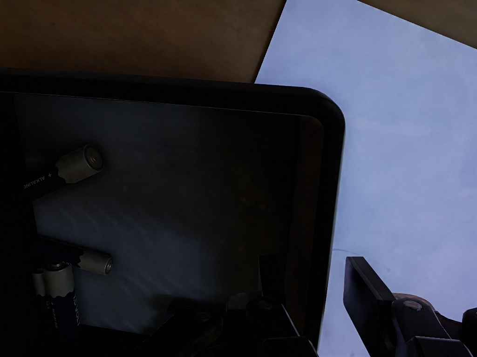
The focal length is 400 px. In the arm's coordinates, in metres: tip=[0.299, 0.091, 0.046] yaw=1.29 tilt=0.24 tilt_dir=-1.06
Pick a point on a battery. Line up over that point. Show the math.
Battery: at (46, 184)
Going straight down, the gripper lands at: (309, 234)
Gap right in the picture ~ -0.128 m
Gap up in the picture ~ 0.024 m
Picture right, in the arm's axes = (cos(yaw), sin(yaw)) = (cos(1.29), sin(1.29)) = (0.277, 0.961)
Picture up, in the arm's axes = (-sin(yaw), cos(yaw)) = (-0.961, 0.277)
Move = gap right * picture right + gap up * picture up = -0.128 * (0.277, 0.961) + 0.024 * (-0.961, 0.277) = (-0.059, -0.116) m
Target = tip + move = (0.299, 0.091) + (-0.059, -0.116) = (0.240, -0.025) m
Length of the move = sqrt((-0.059)**2 + (-0.116)**2) = 0.130 m
Lined up already (within 0.02 m)? 0.130 >= 0.02, so no
